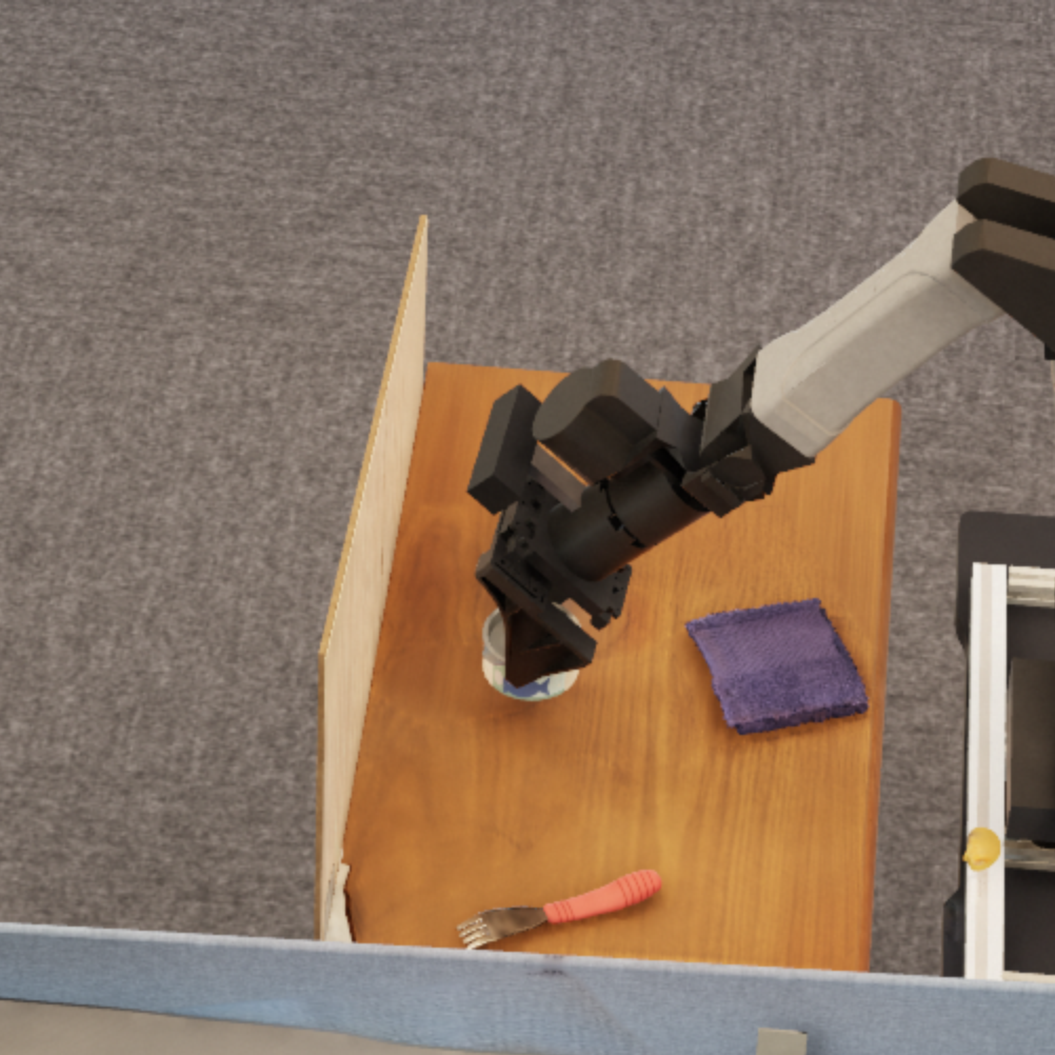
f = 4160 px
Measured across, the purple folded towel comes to 0.10 m.
